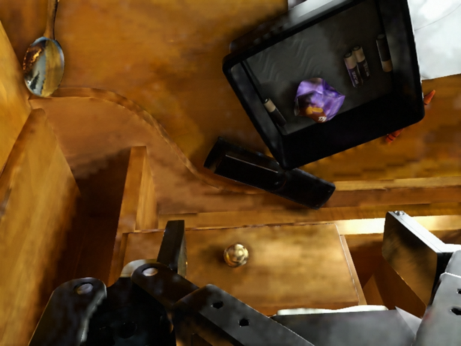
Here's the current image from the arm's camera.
To line the gripper up with the metal spoon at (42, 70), it should move 206 millimeters left and 62 millimeters up.
For the tool tip to get to the surface at (133, 47), move it 110 millimeters left, 86 millimeters up and 258 millimeters forward.
Straight-line range from the fingertips to the thin battery at (282, 123): 294 millimeters.
Seen from the camera, the metal spoon lies at a depth of 391 millimeters.
The in-plane displacement between the gripper axis and the surface at (207, 22) amounts to 32 millimeters left and 109 millimeters up.
The surface at (378, 27) sits 298 millimeters from the gripper's fingertips.
In this image, the depth of the surface at (207, 22) is roughly 374 millimeters.
